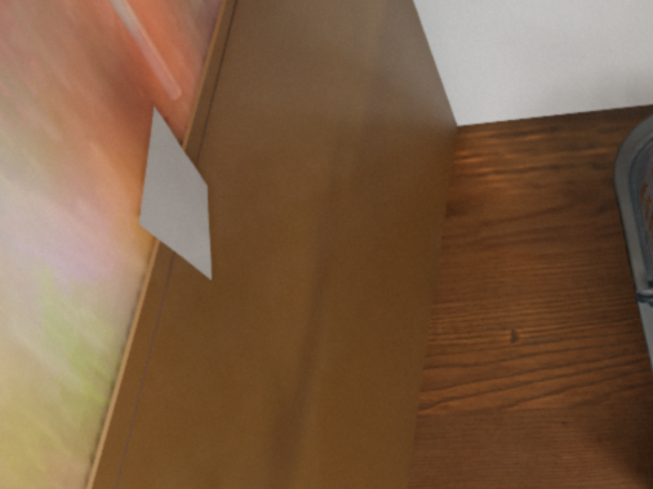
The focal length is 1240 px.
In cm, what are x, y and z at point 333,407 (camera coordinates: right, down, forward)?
(0.6, 13.8, 105.7)

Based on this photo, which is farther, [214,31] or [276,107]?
[276,107]

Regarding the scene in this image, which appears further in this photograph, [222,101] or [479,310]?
[479,310]

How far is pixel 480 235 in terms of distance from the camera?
1.396 m

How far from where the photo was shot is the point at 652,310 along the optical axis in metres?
1.004

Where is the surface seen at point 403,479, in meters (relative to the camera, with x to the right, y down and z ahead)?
(0.077, 0.237, 1.264)

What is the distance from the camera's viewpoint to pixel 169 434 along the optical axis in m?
0.764

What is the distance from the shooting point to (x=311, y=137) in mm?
1000

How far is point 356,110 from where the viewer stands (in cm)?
111.1

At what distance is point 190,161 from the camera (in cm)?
78.1

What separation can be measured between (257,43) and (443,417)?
55.3cm

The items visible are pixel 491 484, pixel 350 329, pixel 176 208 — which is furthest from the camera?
pixel 491 484

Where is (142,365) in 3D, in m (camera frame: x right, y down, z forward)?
(-0.108, 0.071, 0.729)

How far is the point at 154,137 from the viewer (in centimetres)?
73.2

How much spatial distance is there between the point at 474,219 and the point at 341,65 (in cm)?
39.4

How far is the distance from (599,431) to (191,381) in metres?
0.589

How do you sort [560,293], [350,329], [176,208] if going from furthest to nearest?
[560,293] → [350,329] → [176,208]

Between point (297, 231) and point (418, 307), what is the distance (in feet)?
1.225

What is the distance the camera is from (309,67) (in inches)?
39.09

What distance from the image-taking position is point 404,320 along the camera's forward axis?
1.264 m

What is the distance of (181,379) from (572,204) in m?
0.718

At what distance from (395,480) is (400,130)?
348 millimetres

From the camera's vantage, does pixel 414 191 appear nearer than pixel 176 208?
No
